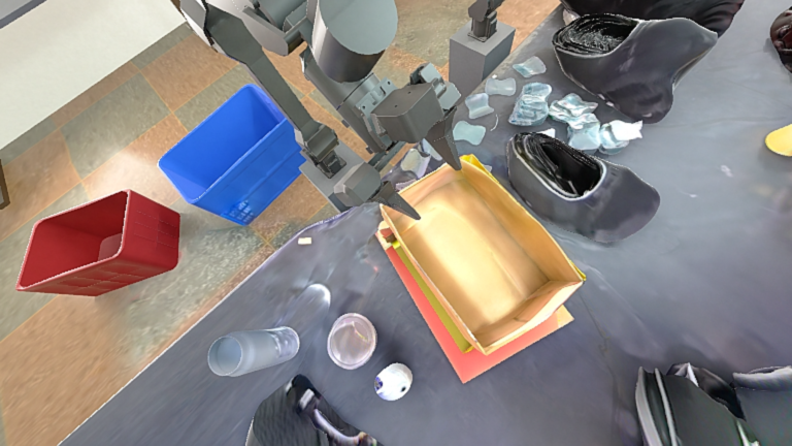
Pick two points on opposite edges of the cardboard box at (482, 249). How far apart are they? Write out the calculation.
True size ≈ 30.4 cm
Opposite edges: (429, 174), (536, 325)
Size in the image = √((536 − 429)² + (325 − 174)²) = 185 px
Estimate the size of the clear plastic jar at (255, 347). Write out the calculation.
True size ≈ 16.2 cm
Opposite edges: (208, 361), (297, 336)
Size in the image = √((297 − 208)² + (361 − 336)²) = 92 px
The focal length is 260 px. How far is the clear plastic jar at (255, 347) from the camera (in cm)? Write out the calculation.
Depth = focal length × true size / size in the image = 260 × 16.2 / 92 = 45.8 cm
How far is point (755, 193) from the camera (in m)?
0.52
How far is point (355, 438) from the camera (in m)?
0.46
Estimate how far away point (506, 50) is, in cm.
84.5
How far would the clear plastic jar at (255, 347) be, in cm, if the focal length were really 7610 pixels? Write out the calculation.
Depth = focal length × true size / size in the image = 7610 × 16.2 / 92 = 1340.0 cm
